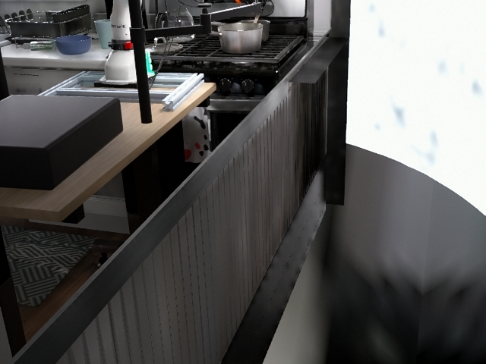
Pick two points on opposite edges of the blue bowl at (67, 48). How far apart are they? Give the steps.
Actual span ~ 15.6 cm
Opposite edges: (55, 45), (90, 45)
Apparent span = 90 - 55 = 35 px
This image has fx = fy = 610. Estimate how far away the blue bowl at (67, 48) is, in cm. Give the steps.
Distance = focal length * actual span / apparent span = 610 * 15.6 / 35 = 271.9 cm
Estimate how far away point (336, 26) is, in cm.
296.3
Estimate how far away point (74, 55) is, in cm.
280.3
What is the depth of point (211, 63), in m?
2.690
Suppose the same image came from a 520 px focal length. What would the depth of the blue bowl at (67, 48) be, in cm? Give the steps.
Distance = focal length * actual span / apparent span = 520 * 15.6 / 35 = 231.8 cm
